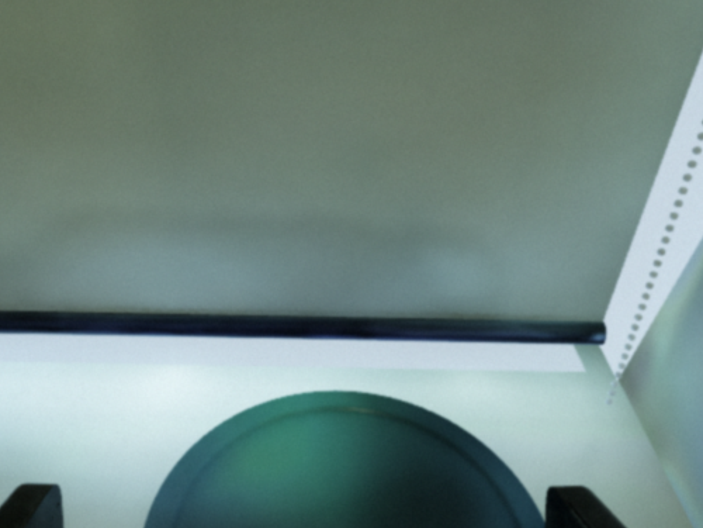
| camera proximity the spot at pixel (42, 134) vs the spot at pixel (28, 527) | The spot at pixel (28, 527). |
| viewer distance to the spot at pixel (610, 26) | 35 centimetres. |
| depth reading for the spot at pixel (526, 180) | 39 centimetres. |
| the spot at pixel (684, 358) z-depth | 40 centimetres. |
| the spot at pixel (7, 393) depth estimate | 43 centimetres. |
